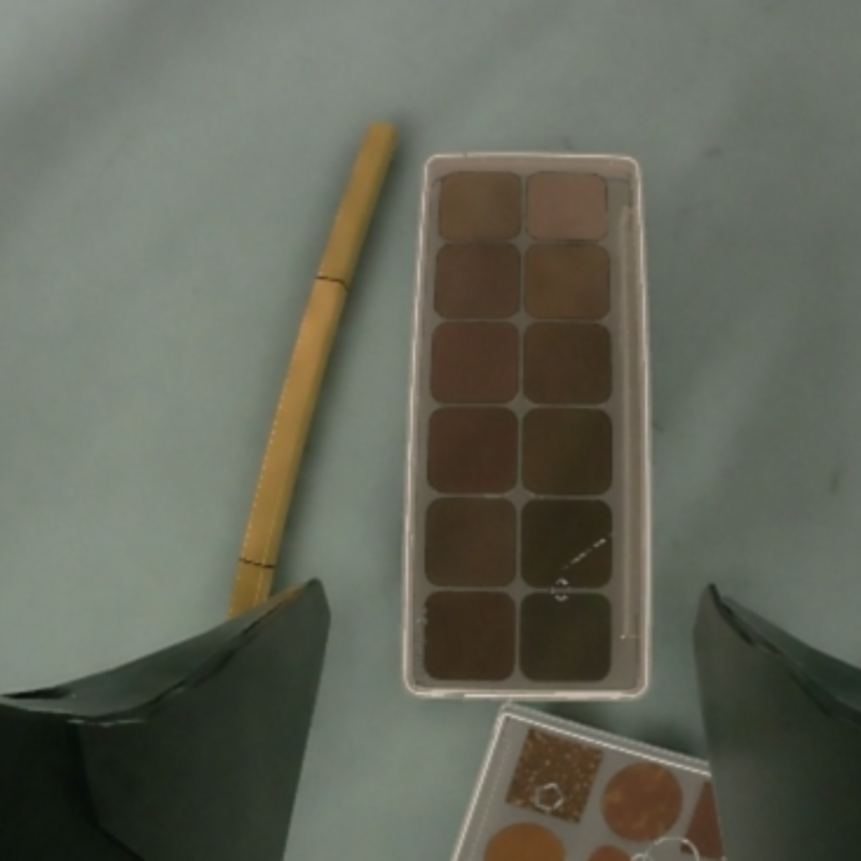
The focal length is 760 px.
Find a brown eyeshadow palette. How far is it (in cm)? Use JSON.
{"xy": [507, 496], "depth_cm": 15.8}
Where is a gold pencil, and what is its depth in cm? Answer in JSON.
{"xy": [315, 327], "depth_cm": 16.7}
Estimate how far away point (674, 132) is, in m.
0.178
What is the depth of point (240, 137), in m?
0.179
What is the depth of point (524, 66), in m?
0.180
